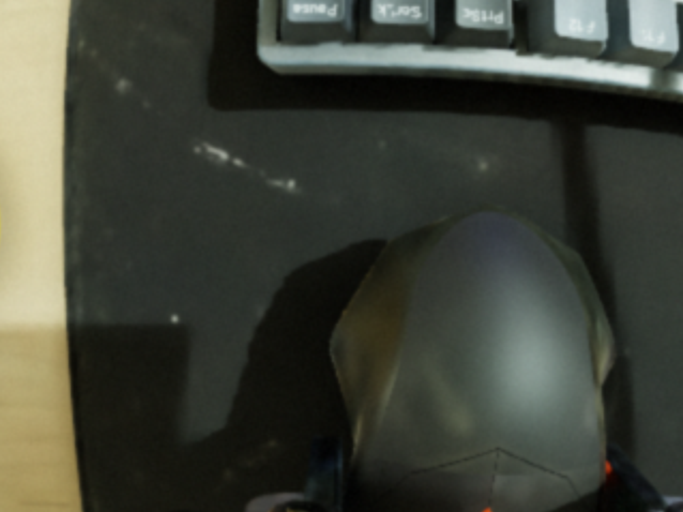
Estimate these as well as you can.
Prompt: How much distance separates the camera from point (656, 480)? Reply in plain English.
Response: Relative to the camera, point (656, 480) sits at a depth of 20.1 centimeters.

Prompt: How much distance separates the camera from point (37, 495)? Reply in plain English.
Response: Relative to the camera, point (37, 495) sits at a depth of 21.2 centimeters.

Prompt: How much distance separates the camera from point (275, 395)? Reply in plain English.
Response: Relative to the camera, point (275, 395) sits at a depth of 20.1 centimeters.

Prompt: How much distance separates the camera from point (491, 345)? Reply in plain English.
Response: Relative to the camera, point (491, 345) sits at a depth of 12.9 centimeters.

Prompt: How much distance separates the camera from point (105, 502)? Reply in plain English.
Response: Relative to the camera, point (105, 502) sits at a depth of 20.8 centimeters.

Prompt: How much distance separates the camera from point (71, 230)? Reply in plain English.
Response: Relative to the camera, point (71, 230) sits at a depth of 19.6 centimeters.

